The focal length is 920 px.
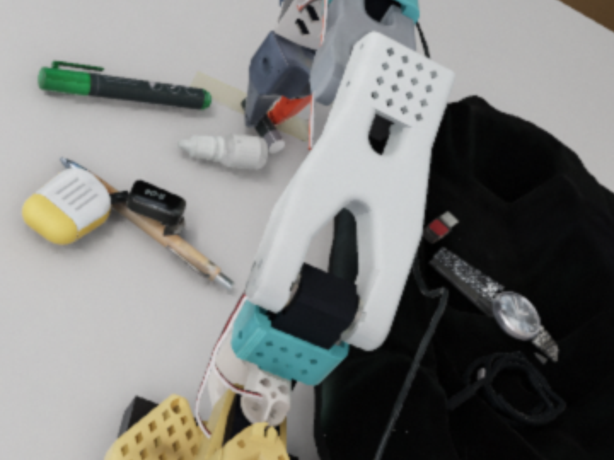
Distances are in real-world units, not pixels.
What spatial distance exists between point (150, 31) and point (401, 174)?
34.9 centimetres

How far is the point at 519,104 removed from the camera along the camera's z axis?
3.108ft

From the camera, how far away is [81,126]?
618mm

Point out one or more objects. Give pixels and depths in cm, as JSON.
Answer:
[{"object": "silver wristwatch", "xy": [500, 305], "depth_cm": 66.3}, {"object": "black coiled cord", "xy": [531, 416], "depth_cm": 62.0}, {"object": "white dropper bottle", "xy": [234, 155], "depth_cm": 65.1}, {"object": "marker", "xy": [111, 91], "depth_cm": 63.8}]

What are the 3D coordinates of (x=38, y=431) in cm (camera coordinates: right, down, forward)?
(-13.8, 10.4, 46.2)

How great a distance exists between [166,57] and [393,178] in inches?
12.88

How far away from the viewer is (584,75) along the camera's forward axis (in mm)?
1067

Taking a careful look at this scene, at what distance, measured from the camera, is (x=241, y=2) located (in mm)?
812

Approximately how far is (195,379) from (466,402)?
0.595 ft

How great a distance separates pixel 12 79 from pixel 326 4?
0.222m

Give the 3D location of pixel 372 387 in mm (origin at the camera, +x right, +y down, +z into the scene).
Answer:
(37, 90, 525)

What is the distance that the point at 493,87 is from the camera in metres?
0.943

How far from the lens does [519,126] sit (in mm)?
780

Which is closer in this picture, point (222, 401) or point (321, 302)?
point (321, 302)

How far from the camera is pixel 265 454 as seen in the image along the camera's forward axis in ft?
1.376

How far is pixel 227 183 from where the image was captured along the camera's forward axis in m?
0.656

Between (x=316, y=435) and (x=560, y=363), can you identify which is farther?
(x=560, y=363)
